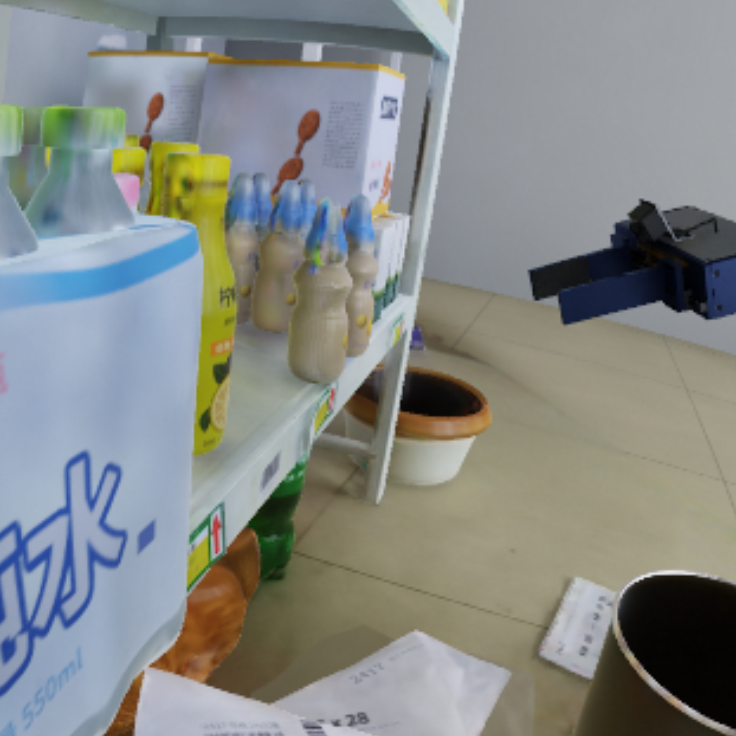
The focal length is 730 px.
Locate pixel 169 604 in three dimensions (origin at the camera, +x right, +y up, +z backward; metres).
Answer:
(-0.084, -0.099, -0.286)

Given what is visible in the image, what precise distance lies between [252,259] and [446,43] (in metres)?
0.430

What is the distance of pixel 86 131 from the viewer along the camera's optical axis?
226 mm

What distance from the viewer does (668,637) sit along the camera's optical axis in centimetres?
68.6

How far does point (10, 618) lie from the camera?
17.3 cm

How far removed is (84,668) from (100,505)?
0.199ft

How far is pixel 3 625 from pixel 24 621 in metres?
0.011

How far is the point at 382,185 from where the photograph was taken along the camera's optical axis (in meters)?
0.972

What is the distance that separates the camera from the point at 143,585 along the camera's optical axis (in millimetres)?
259

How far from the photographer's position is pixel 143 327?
225 mm

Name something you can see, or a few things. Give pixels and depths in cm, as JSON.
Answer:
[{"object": "olive-brown bin", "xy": [694, 666], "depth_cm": 68.5}, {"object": "beige drink bottle", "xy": [327, 242], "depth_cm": 64.2}, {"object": "white sheet", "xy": [436, 704], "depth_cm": 76.0}]

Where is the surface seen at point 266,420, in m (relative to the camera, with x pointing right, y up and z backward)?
(-0.082, -0.042, -0.582)

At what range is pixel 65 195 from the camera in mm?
231

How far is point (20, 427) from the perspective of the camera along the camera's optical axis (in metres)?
0.168
